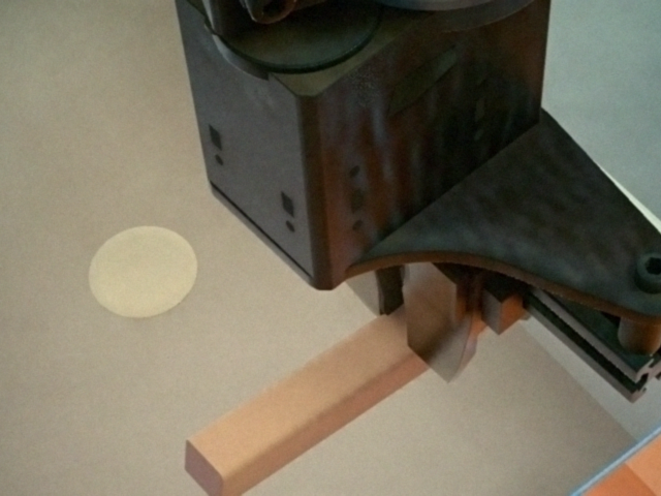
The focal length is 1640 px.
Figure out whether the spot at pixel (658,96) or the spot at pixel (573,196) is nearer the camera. spot at pixel (573,196)
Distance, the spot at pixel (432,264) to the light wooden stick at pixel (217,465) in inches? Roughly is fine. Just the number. 2
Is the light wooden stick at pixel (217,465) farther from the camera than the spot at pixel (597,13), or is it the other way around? spot at pixel (597,13)
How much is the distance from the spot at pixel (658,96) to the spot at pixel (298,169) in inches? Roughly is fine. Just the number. 36
